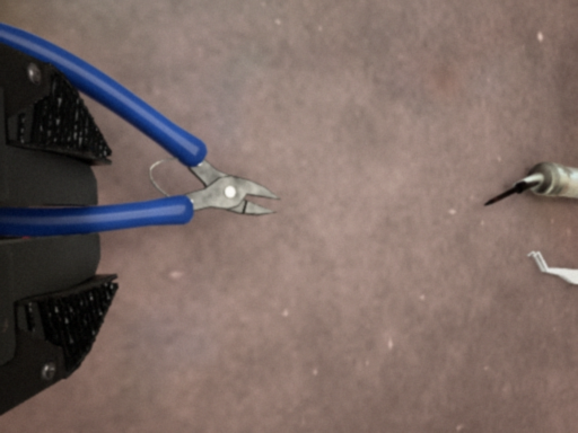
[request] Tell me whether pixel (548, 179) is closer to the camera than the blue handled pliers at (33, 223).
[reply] No.
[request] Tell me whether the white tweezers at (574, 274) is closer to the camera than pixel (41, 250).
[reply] No.
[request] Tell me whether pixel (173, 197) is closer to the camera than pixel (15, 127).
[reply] No.
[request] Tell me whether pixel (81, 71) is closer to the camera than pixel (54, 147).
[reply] No.
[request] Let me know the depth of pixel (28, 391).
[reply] ~13.6 cm.
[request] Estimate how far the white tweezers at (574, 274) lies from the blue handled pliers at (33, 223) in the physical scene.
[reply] ~33.7 cm.
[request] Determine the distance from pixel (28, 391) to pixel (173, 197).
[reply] ~8.8 cm.
